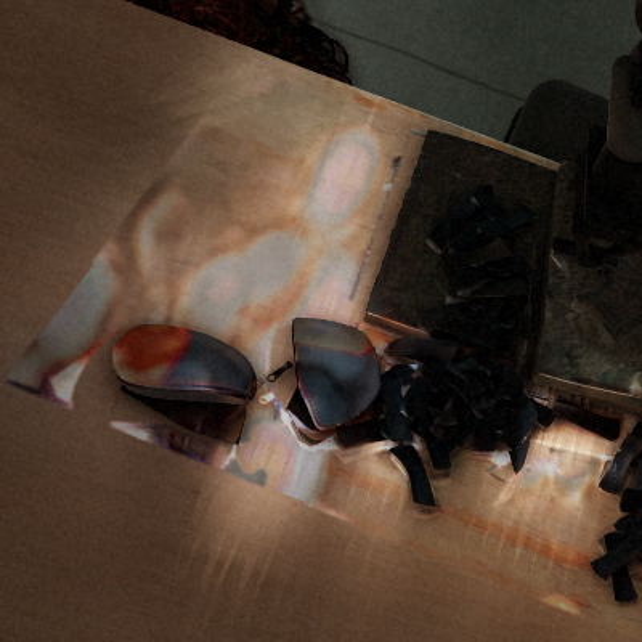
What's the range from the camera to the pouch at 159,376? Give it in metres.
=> around 1.63 m
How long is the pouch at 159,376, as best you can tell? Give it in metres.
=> around 0.12 m
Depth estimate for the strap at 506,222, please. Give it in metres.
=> around 1.81 m
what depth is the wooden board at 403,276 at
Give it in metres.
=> around 1.76 m
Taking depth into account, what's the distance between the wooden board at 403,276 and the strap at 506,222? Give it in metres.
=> around 0.11 m
